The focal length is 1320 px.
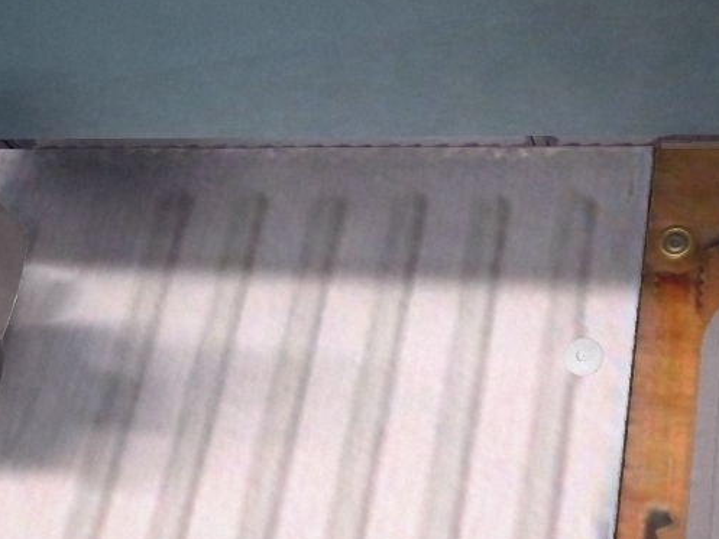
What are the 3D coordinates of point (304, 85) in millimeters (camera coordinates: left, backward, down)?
(9, -213, -29)

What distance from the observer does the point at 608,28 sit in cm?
18.3

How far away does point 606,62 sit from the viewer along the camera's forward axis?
0.19m

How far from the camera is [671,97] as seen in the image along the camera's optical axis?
7.77 inches

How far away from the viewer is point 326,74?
0.684 ft

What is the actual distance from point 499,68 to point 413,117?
2.4 centimetres

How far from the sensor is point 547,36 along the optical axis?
0.615 ft

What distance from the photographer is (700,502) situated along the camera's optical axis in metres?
0.23

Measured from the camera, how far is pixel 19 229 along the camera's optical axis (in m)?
0.27

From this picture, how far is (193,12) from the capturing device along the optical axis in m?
0.20

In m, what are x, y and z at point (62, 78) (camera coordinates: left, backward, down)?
(0.049, -0.225, -0.032)

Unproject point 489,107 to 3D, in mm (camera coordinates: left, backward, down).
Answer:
(-21, -210, -26)

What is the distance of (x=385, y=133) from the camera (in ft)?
0.74
